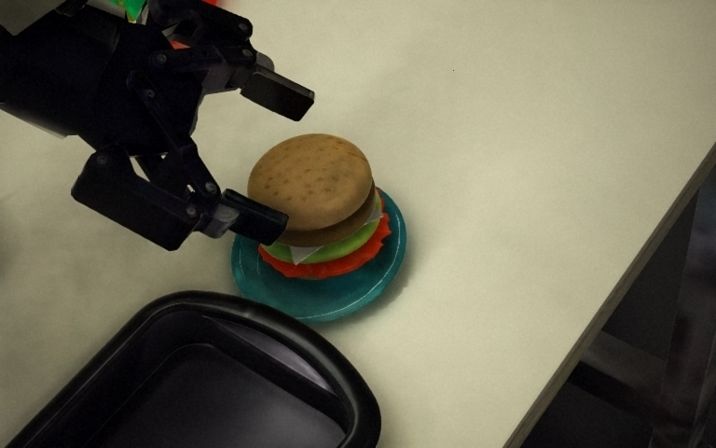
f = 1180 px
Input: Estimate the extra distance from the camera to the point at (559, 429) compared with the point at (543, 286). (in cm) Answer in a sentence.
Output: The gap is 81.8 centimeters.
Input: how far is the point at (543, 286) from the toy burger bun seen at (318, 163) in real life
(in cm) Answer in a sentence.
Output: My estimate is 14.1 centimeters.
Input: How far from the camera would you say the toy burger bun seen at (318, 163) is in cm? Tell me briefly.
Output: Depth: 62.2 centimeters.
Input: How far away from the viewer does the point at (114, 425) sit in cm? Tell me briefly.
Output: Somewhere near 61.6 centimeters.
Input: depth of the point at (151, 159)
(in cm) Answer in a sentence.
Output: Its depth is about 60.0 centimeters.
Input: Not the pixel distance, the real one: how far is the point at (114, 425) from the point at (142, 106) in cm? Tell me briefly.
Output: Somewhere around 16.8 centimeters.
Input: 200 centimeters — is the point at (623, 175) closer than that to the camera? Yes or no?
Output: yes
